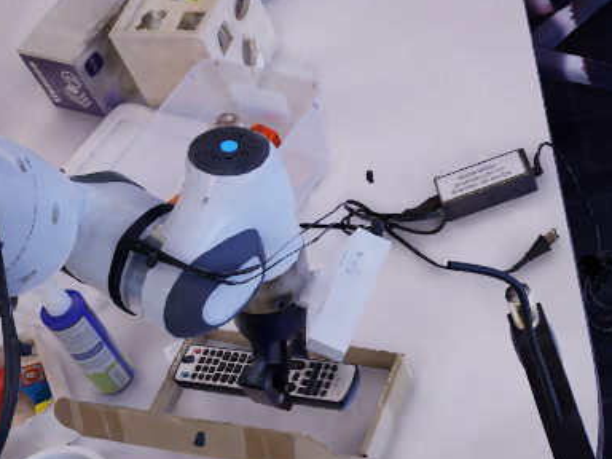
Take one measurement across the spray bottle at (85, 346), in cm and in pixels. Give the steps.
Physical size ~ 5.1 cm
Edges: (70, 358), (108, 330)
Apparent size = sqrt((108 - 70)**2 + (358 - 330)**2) = 47 px
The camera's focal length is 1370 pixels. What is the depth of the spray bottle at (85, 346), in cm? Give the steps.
Distance = focal length * physical size / apparent size = 1370 * 5.1 / 47 = 148.7 cm
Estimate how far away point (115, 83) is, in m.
1.86
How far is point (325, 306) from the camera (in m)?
1.24
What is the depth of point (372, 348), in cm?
148.4
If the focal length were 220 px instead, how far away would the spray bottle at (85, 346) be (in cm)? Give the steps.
Distance = focal length * physical size / apparent size = 220 * 5.1 / 47 = 23.9 cm
